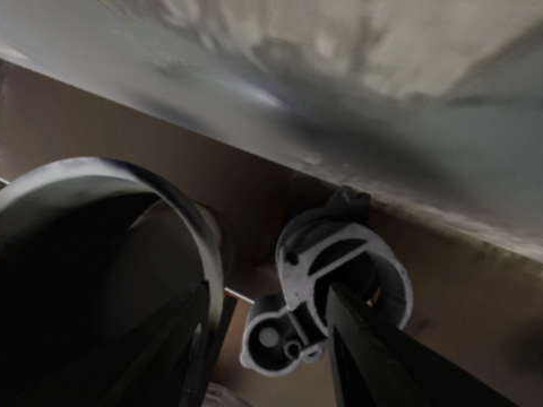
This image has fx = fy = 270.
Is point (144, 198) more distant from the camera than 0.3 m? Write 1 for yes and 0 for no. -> 0
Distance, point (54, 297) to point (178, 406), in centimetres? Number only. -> 13.3
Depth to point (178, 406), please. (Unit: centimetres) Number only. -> 7.1
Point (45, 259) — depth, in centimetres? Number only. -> 15.0
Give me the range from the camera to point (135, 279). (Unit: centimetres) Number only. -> 24.8
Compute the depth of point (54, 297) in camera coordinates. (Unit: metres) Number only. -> 0.154
